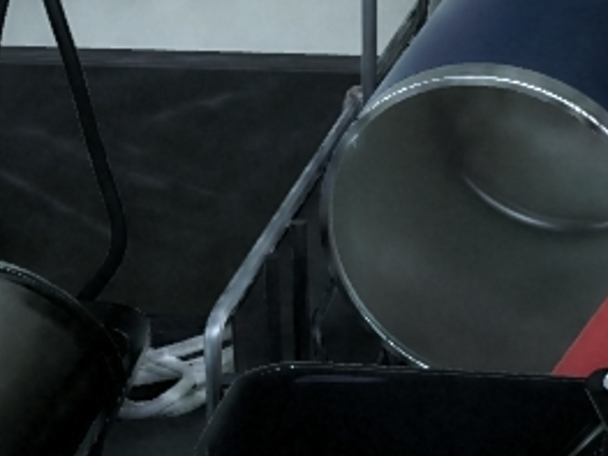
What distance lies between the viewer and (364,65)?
0.696 m

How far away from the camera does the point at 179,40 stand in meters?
0.985

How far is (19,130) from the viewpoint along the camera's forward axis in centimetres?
99.2

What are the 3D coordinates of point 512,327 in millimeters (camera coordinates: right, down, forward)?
(55, 26, 659)

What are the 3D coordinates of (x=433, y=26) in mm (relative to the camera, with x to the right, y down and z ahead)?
(34, -52, 649)

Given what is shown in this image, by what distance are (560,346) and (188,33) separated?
1.219 feet

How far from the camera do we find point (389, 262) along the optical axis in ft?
2.156

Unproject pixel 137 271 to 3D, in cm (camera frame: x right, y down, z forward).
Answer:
(-6.7, 1.8, 100.4)

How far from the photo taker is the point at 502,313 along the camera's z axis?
665mm

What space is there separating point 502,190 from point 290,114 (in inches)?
10.77

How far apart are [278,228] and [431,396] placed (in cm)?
8.0

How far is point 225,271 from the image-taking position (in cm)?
99.6

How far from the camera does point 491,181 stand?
70.2cm

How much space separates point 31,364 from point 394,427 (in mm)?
264

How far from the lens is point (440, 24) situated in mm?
645

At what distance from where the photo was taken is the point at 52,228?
1005 mm
